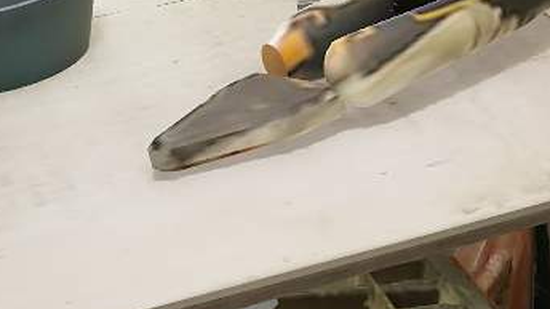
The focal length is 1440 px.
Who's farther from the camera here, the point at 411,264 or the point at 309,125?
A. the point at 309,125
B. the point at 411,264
B
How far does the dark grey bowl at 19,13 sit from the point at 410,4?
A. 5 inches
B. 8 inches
A
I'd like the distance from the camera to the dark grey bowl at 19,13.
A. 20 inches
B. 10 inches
A
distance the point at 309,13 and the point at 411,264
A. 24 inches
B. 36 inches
A
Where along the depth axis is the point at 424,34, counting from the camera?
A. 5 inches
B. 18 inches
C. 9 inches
B
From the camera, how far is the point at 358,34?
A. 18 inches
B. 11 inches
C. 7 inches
A
